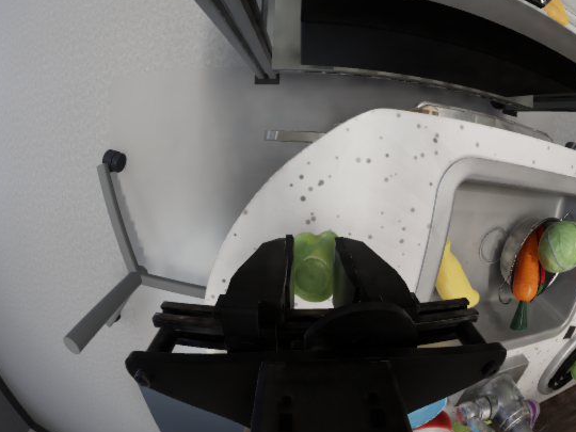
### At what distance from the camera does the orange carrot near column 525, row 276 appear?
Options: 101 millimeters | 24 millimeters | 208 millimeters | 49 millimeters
208 millimeters

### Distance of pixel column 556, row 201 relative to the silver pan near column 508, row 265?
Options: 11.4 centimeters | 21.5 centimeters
11.4 centimeters

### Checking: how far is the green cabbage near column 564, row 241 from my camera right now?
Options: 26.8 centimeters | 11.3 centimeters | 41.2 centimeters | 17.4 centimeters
17.4 centimeters

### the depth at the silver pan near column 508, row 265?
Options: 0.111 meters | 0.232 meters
0.232 meters

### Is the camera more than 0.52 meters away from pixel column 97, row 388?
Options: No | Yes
Yes

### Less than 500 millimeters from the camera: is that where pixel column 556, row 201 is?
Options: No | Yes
Yes

